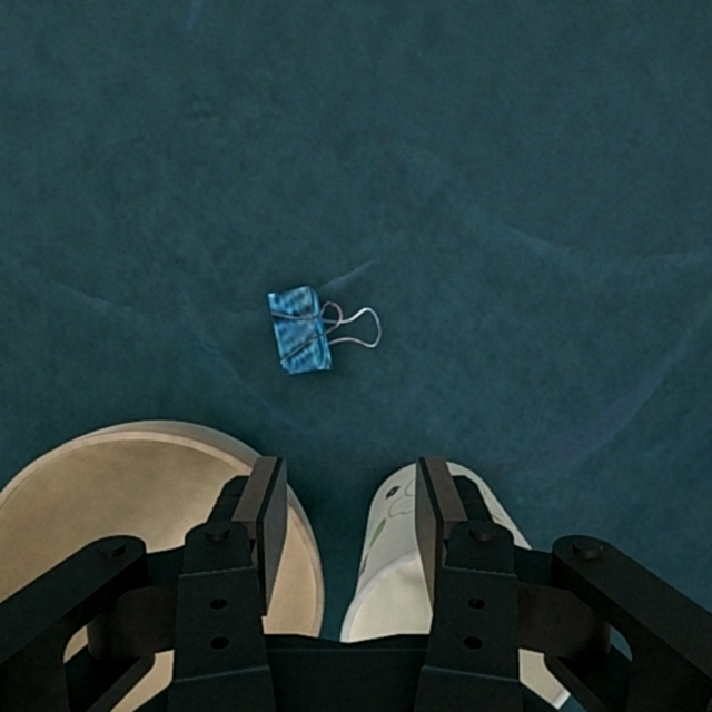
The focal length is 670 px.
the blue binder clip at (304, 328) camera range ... 24.9 centimetres.
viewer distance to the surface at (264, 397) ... 26.6 centimetres.
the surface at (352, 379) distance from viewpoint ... 26.4 centimetres.
